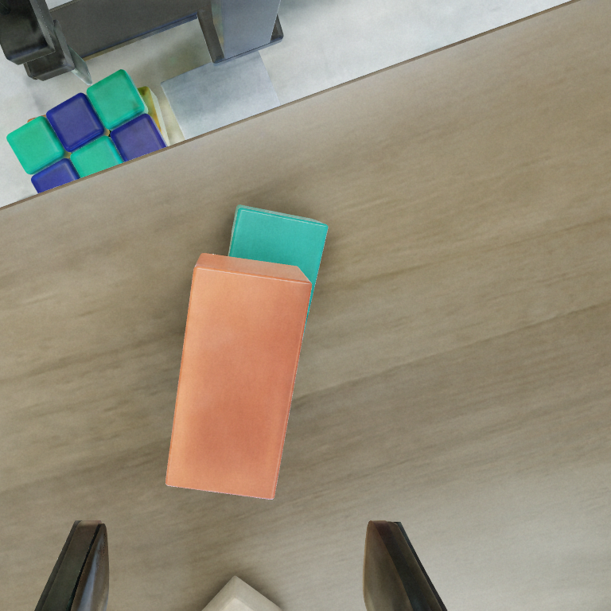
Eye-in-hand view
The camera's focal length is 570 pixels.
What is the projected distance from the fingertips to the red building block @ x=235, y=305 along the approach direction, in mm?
17 mm

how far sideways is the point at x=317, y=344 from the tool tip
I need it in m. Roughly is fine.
Right 0.03 m

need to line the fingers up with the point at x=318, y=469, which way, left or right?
Right

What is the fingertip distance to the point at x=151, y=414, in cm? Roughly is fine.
10 cm

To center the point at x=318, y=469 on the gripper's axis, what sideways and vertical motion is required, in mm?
Right 36 mm, down 30 mm

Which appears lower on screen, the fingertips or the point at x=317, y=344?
The fingertips

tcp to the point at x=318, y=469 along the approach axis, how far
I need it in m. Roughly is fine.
0.09 m

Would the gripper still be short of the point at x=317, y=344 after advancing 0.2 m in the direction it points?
No

